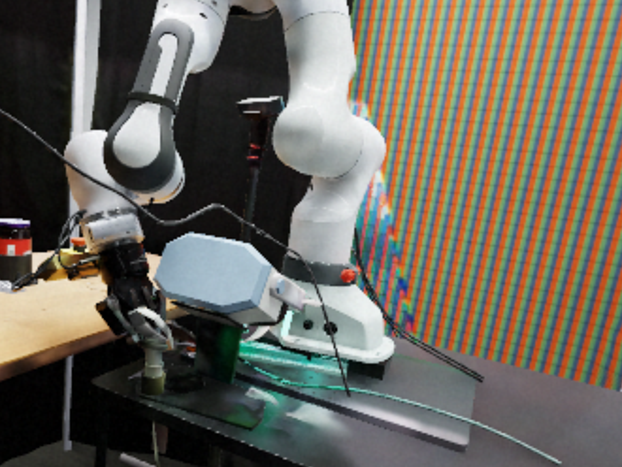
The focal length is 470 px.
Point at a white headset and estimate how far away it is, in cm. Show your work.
Position in the image: (204, 277)
Opposite edges: (165, 246), (285, 316)
Size in pixels = sqrt((285 - 165)**2 + (316 - 246)**2) = 139 px
Real size ~ 19.4 cm
Depth = focal length * real size / size in pixels = 470 * 19.4 / 139 = 65.6 cm
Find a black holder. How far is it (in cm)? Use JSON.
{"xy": [6, 266], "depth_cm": 101.4}
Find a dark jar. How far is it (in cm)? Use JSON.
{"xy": [6, 241], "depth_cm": 100.6}
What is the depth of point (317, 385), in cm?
73.1
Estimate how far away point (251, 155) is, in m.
1.26
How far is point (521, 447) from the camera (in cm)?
64.8
